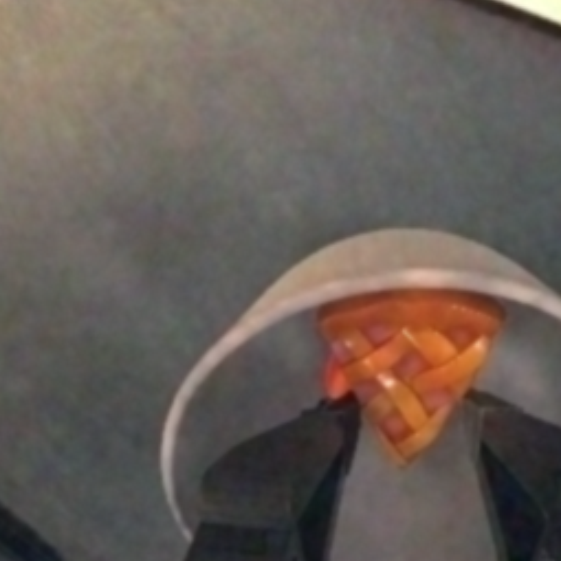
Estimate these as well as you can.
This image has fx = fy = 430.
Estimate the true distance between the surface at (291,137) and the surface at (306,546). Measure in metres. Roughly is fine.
about 0.15 metres
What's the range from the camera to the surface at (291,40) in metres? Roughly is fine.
about 0.16 metres
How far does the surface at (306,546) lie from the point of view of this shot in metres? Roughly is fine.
about 0.10 metres
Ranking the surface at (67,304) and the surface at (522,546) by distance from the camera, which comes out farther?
the surface at (67,304)
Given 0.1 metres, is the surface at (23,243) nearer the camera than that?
no
